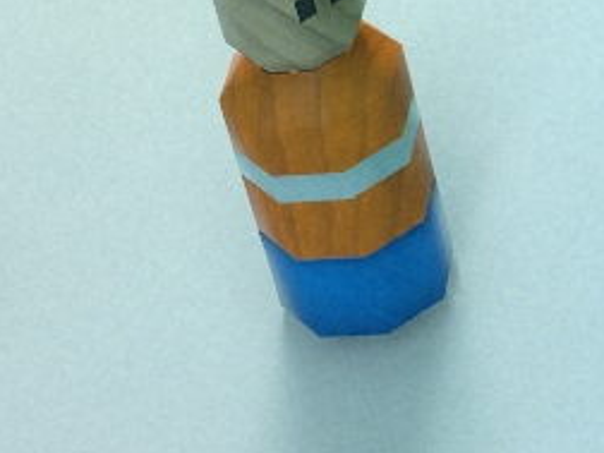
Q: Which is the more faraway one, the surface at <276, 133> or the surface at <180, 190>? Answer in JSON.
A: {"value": "surface at <180, 190>"}
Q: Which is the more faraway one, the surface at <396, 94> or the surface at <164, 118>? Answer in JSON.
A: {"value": "surface at <164, 118>"}
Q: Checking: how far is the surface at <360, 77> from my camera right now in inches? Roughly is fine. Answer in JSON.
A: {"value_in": 13}
